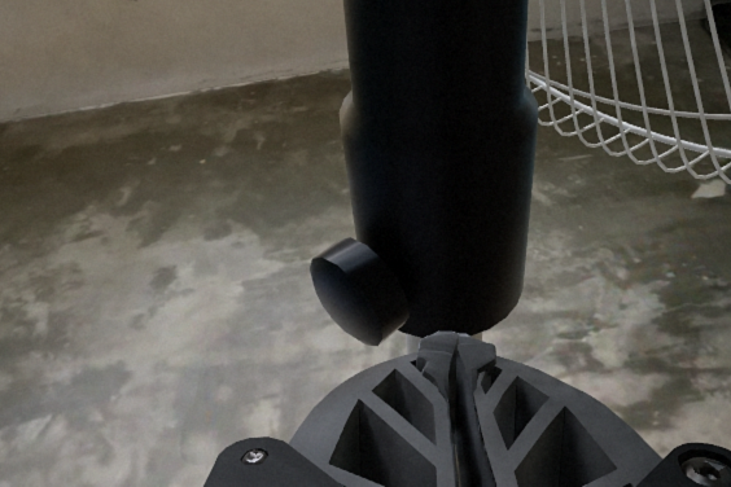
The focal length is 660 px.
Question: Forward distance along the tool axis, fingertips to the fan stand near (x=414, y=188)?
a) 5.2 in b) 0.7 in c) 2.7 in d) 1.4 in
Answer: d

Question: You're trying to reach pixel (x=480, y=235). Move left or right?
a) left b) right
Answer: b

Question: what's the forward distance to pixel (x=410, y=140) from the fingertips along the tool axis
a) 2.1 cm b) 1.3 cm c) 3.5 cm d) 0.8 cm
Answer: c

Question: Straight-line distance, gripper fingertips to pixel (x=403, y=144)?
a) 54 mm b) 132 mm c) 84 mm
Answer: a

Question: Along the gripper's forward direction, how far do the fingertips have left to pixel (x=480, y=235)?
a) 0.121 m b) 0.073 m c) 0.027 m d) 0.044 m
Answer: d

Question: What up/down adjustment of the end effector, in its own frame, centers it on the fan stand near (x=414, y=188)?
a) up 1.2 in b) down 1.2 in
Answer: a

